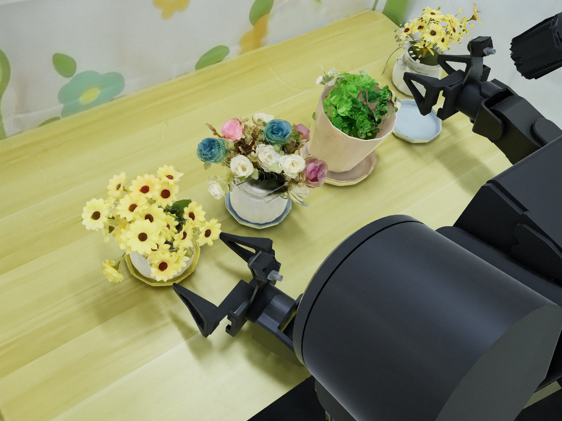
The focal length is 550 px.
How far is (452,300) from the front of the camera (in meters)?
0.27

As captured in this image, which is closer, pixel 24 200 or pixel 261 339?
pixel 261 339

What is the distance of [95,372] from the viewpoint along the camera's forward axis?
70.9 cm

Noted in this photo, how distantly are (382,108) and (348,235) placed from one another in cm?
21.7

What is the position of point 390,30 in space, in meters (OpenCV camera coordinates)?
(0.246, -0.403, 1.221)

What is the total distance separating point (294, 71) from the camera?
43.24 inches

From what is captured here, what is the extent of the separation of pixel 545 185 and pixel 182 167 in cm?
68.0

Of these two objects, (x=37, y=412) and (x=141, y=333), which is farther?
(x=141, y=333)

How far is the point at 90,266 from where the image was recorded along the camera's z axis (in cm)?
79.4

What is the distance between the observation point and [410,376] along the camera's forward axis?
0.856 feet

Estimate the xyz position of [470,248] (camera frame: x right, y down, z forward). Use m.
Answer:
(0.117, 0.024, 0.336)

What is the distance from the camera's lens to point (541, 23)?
13.99 inches

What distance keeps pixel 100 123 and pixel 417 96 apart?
55.0 centimetres

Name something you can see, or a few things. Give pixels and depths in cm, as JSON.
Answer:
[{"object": "potted yellow flowers", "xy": [169, 233], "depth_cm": 67.7}, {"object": "pink pot", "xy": [347, 97], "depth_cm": 88.1}]

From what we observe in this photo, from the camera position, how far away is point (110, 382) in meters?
0.70

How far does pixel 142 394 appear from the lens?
702 millimetres

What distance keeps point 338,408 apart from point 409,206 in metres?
0.63

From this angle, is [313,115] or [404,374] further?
[313,115]
